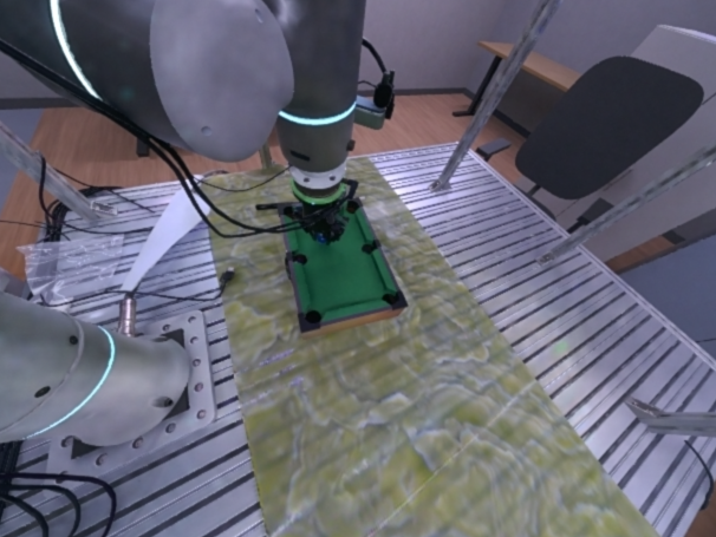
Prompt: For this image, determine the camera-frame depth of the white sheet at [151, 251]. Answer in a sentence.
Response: The depth is 18.4 inches.

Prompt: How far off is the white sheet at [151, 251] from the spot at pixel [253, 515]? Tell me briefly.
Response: ~20.6 inches

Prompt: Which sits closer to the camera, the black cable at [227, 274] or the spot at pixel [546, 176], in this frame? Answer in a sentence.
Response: The black cable at [227, 274] is nearer.

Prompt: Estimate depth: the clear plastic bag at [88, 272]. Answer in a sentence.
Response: Its depth is about 18.2 inches.

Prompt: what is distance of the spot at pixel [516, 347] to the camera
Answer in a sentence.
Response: The depth is 22.2 inches.

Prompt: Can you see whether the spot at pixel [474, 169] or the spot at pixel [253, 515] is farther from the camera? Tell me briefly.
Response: the spot at pixel [474, 169]

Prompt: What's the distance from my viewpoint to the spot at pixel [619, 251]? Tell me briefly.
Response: 55.4 inches, roughly.

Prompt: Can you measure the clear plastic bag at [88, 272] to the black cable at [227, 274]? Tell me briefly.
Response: Just about 11.1 inches.

